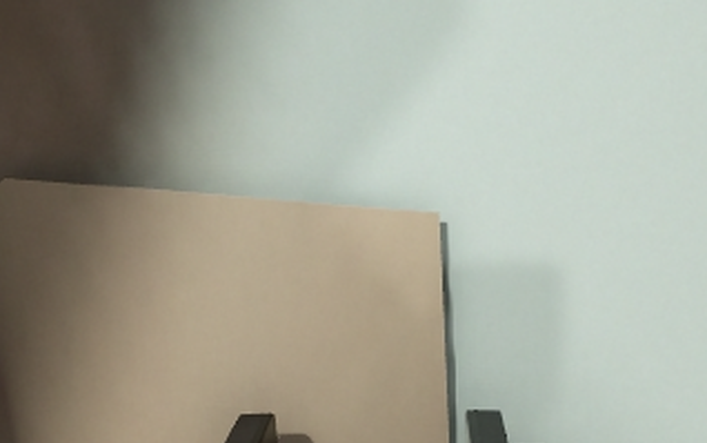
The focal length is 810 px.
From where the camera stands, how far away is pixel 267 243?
16.3cm

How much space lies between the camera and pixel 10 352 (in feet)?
0.559

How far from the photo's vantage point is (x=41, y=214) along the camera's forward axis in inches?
6.52

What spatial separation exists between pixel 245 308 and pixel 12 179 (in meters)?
0.053

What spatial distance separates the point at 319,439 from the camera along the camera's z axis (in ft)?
0.553

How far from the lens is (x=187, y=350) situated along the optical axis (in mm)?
167

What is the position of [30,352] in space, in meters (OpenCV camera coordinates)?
(-0.067, 0.027, 0.170)

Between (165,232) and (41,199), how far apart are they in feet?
0.084

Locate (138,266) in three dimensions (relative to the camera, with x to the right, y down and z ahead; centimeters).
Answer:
(-4.3, 0.9, 16.5)

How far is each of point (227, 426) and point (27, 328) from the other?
0.046 metres

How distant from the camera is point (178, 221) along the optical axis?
0.163 metres

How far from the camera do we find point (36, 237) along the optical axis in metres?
0.166

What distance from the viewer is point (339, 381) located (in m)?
0.166

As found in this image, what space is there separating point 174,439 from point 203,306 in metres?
0.030

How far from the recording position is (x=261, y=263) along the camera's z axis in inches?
6.43

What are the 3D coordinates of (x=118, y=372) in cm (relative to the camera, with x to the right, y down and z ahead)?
(-4.8, 3.1, 16.9)

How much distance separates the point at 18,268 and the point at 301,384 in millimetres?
62
